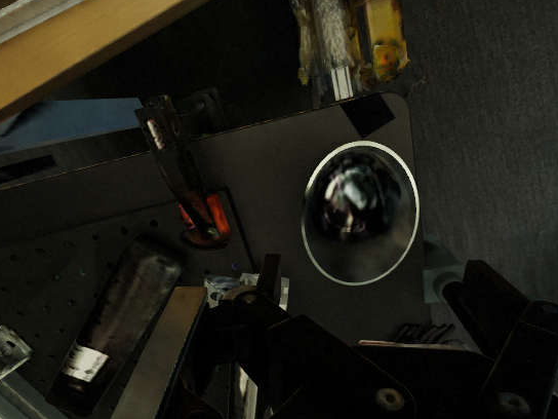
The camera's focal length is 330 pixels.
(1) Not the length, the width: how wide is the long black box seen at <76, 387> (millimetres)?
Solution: 44 millimetres
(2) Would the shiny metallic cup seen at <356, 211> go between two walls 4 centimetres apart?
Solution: no
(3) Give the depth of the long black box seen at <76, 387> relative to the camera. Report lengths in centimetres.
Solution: 29.6 centimetres
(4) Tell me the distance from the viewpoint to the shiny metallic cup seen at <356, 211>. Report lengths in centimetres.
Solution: 26.5 centimetres
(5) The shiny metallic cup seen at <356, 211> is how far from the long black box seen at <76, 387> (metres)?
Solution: 0.289 metres
